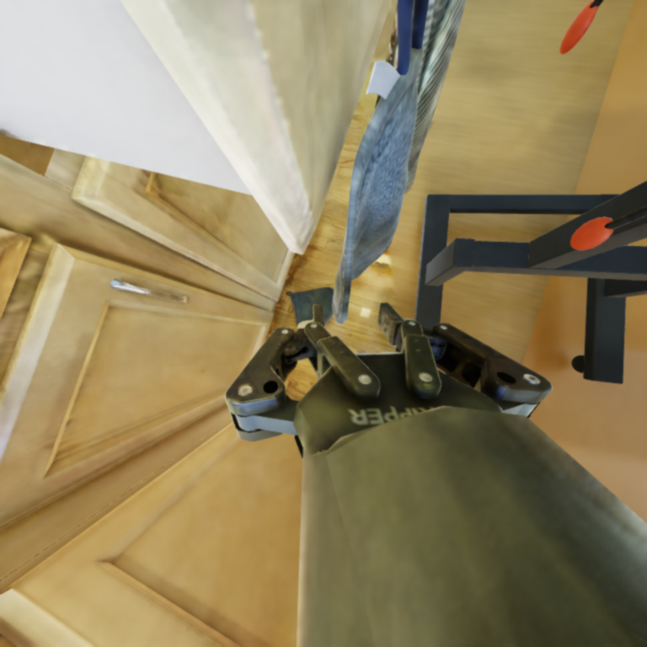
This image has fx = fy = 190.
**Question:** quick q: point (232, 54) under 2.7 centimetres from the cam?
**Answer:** No.

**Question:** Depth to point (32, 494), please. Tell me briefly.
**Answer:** The camera sees point (32, 494) at a depth of 23.1 centimetres.

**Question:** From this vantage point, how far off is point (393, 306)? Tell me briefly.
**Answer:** Point (393, 306) appears at a camera distance of 82.7 centimetres.

